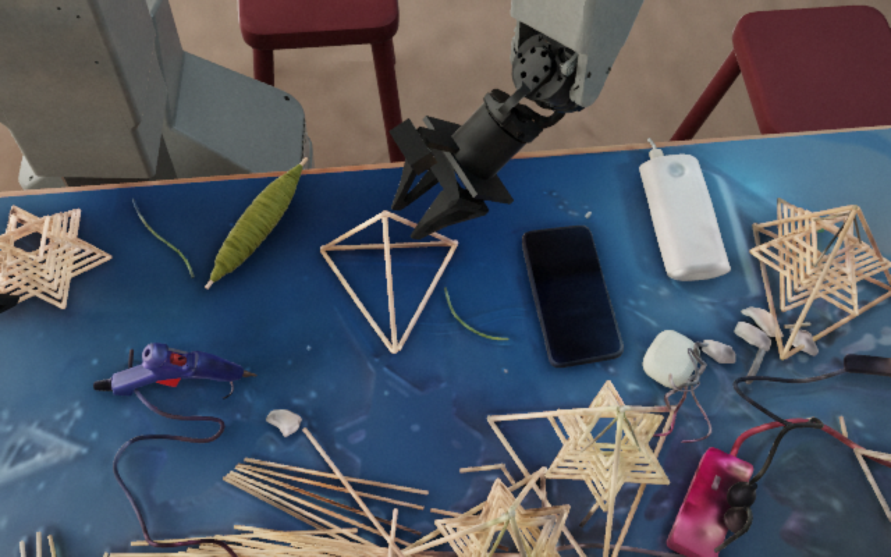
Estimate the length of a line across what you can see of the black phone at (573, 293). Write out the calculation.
True span ≈ 8.3 cm
Opposite edges: (536, 303), (606, 286)
Span in pixels = √((606 - 536)² + (303 - 286)²) = 72 px
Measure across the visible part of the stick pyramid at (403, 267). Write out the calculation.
True span ≈ 12.3 cm
Opposite edges: (355, 302), (446, 237)
Span in pixels = √((446 - 355)² + (302 - 237)²) = 112 px
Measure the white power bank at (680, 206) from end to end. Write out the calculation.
True span ≈ 15.4 cm
Opposite edges: (666, 156), (701, 279)
Span in pixels = √((701 - 666)² + (279 - 156)²) = 128 px
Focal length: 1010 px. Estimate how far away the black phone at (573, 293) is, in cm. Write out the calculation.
Distance from the camera = focal length × true span / span in pixels = 1010 × 8.3 / 72 = 116.4 cm
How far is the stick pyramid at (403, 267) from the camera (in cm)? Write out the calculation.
Distance from the camera = focal length × true span / span in pixels = 1010 × 12.3 / 112 = 110.9 cm
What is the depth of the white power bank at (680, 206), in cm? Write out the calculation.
Distance from the camera = focal length × true span / span in pixels = 1010 × 15.4 / 128 = 121.5 cm
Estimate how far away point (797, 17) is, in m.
1.85
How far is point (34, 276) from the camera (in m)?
1.07
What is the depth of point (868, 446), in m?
1.06
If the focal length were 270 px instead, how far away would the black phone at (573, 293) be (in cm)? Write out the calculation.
Distance from the camera = focal length × true span / span in pixels = 270 × 8.3 / 72 = 31.1 cm
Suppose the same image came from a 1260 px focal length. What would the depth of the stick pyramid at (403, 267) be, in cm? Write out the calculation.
Distance from the camera = focal length × true span / span in pixels = 1260 × 12.3 / 112 = 138.4 cm
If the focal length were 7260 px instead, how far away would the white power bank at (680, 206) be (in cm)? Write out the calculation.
Distance from the camera = focal length × true span / span in pixels = 7260 × 15.4 / 128 = 873.5 cm
